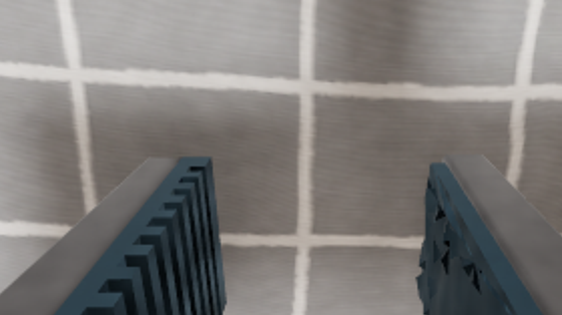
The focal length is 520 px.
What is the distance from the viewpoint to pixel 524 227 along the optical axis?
1.91 inches

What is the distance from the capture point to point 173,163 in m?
0.07

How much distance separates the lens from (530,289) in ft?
0.13

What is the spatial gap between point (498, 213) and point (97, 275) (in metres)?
0.04

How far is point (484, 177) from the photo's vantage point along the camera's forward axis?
0.203ft

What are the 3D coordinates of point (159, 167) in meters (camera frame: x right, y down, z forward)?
(-0.016, 0.002, 0.070)

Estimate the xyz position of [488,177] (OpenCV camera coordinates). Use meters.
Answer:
(0.026, 0.003, 0.062)

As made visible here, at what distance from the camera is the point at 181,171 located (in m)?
0.07

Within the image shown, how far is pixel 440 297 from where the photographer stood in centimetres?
6.1

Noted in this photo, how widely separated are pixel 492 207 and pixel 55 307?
0.04 metres

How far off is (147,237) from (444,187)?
35mm

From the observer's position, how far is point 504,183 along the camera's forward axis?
60 mm

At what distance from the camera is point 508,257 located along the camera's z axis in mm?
44

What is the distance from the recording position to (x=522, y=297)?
0.126ft

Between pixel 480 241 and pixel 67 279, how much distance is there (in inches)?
1.46

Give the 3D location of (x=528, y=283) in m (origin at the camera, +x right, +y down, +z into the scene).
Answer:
(0.020, 0.010, 0.040)
